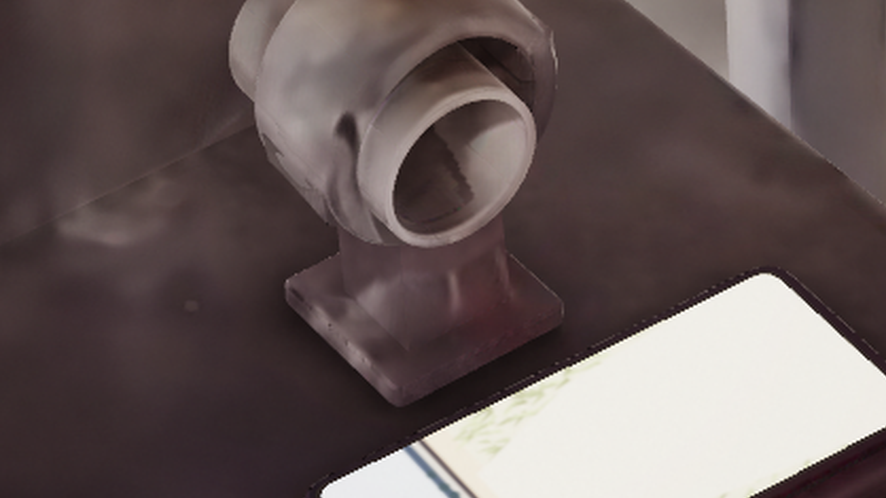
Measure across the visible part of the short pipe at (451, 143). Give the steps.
Actual span ≈ 4.9 cm
Edges: (377, 217), (506, 89)
Apparent span = √((506 − 377)² + (217 − 89)²) = 182 px
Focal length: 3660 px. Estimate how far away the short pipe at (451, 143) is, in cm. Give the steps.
Distance from the camera = focal length × actual span / apparent span = 3660 × 4.9 / 182 = 98.5 cm
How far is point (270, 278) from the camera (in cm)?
106.3
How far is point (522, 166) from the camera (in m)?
0.99
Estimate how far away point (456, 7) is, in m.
0.96
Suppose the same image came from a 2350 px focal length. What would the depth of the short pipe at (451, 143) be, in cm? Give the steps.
Distance from the camera = focal length × actual span / apparent span = 2350 × 4.9 / 182 = 63.3 cm
